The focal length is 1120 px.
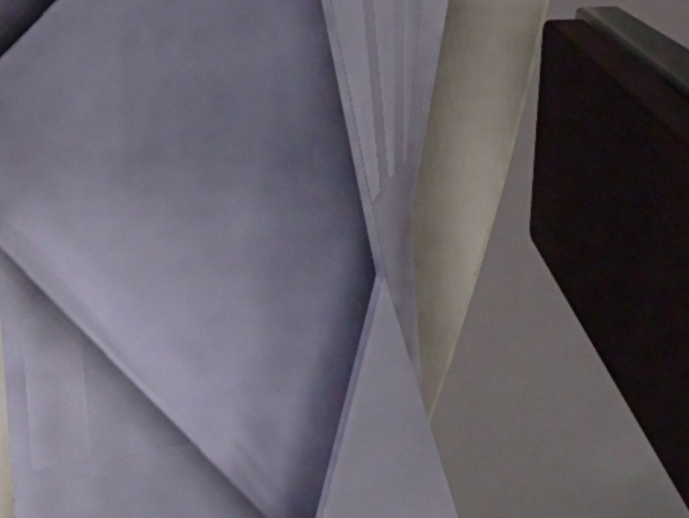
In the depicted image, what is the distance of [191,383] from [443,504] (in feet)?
0.103

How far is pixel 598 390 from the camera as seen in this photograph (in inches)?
34.23

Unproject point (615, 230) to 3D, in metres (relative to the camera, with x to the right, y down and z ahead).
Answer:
(0.018, -0.002, 0.074)

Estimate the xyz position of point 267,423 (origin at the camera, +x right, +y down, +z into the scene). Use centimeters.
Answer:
(-0.6, 1.4, 9.2)

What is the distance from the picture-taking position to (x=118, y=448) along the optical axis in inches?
3.85

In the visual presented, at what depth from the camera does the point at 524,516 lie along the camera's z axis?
893 mm

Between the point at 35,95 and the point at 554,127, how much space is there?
0.040m

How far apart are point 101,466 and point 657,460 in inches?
33.31

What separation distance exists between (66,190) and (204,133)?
12mm

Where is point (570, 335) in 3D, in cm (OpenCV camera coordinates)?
(17.1, 5.8, 85.6)

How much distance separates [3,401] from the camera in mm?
115

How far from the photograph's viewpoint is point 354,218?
88mm

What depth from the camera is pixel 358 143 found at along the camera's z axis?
0.052 metres

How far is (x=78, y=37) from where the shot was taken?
0.273 ft

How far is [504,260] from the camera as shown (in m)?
0.836

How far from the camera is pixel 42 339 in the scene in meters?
0.095
